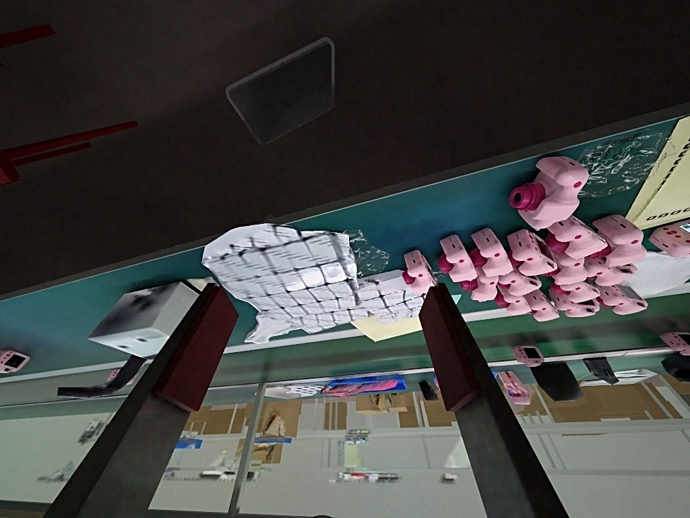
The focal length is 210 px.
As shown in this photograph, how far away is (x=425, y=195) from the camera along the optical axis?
307mm

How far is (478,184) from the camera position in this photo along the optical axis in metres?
0.296

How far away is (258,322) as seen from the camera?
1.777 ft

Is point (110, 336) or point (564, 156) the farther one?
point (110, 336)

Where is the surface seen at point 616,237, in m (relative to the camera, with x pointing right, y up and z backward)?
(0.394, 0.032, -0.310)

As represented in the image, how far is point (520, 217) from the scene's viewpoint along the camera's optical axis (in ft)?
1.105

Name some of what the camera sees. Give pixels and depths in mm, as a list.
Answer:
- black bent strip [116,382]: 465 mm
- dark grey container [288,83]: 799 mm

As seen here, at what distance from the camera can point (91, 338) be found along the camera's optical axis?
0.406 m

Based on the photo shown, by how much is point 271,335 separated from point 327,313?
22.3 cm

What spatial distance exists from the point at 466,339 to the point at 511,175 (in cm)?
31.2

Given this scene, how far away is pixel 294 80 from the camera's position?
792 millimetres

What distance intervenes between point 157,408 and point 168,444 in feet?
0.049

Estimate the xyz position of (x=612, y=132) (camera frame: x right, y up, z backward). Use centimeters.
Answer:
(31.6, 15.0, -25.3)

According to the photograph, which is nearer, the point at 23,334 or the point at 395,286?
the point at 395,286

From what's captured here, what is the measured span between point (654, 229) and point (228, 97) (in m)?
0.911

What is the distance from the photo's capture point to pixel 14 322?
591mm

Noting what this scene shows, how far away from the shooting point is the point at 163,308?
0.398 m

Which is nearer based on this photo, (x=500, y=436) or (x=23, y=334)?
(x=500, y=436)
